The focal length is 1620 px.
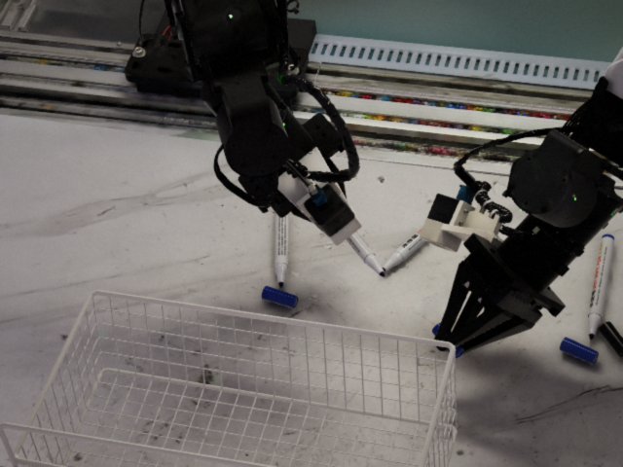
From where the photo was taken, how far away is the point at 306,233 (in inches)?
65.30

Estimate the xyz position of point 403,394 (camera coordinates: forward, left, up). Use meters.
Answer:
(1.514, -0.086, -0.150)

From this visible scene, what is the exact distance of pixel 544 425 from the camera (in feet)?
4.838

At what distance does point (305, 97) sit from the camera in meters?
1.795

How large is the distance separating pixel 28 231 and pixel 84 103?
0.217 m

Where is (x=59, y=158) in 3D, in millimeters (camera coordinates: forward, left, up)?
(1769, 275, 82)

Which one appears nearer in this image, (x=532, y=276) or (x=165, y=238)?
(x=532, y=276)

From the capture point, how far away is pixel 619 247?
160.3 centimetres

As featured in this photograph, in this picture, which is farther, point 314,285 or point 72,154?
point 72,154

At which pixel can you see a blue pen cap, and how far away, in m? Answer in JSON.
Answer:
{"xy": [273, 294], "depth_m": 1.593}

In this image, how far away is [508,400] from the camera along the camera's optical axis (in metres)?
1.497

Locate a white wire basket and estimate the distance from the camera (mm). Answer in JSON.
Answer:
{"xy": [74, 436], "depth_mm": 990}

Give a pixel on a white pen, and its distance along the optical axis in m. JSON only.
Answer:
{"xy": [397, 258], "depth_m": 1.609}

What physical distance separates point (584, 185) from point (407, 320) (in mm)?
277

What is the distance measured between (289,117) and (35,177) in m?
0.388

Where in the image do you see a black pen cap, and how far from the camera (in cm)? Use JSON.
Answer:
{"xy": [616, 340], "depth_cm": 151.2}

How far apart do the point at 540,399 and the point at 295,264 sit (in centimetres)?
29.3

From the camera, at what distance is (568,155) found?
1347 millimetres

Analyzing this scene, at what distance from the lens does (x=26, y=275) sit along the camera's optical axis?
1661 mm

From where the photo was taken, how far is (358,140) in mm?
1753

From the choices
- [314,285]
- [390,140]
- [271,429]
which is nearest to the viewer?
[271,429]
